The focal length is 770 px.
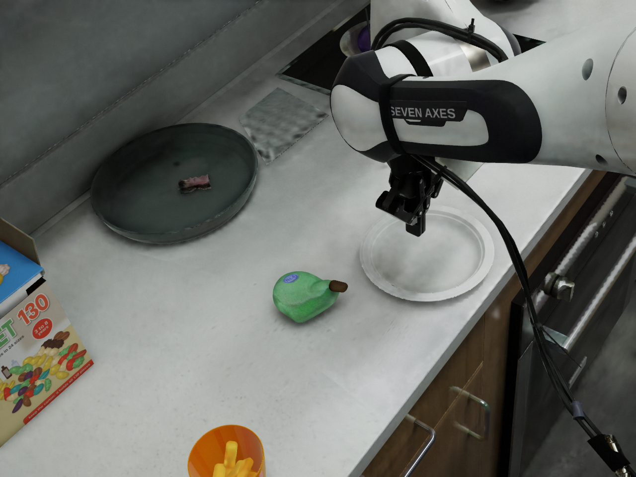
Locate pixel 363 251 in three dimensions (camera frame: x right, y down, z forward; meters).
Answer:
(0.061, 0.018, 1.023)

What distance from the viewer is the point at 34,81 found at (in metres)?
1.084

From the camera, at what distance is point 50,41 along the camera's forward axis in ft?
3.548

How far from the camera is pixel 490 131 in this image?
0.536m

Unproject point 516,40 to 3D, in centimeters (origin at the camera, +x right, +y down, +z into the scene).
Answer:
(18.3, -18.2, 70.6)

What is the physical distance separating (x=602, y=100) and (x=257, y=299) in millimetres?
622

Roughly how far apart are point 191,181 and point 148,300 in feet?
0.729

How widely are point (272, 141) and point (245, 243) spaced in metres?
0.230

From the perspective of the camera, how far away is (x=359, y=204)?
3.670 ft

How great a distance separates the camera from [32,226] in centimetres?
115.7

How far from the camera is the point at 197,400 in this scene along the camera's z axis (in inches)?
35.98

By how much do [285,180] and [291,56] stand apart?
35.3 centimetres

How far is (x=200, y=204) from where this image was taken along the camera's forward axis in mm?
1158

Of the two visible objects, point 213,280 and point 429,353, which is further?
point 213,280

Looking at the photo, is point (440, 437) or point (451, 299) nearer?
point (451, 299)

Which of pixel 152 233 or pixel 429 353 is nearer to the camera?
pixel 429 353

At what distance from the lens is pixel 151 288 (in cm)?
105.4

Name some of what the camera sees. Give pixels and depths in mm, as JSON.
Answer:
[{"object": "toy fry", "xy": [232, 445], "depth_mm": 800}, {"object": "white plate", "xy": [441, 272], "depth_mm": 1003}, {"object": "dark grey round plate", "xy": [154, 164], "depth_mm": 1243}, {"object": "green pear toy", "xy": [300, 303], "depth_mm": 938}, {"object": "small pink brown strip", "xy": [192, 185], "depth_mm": 1173}, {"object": "grey flat square", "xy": [276, 130], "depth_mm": 1269}]
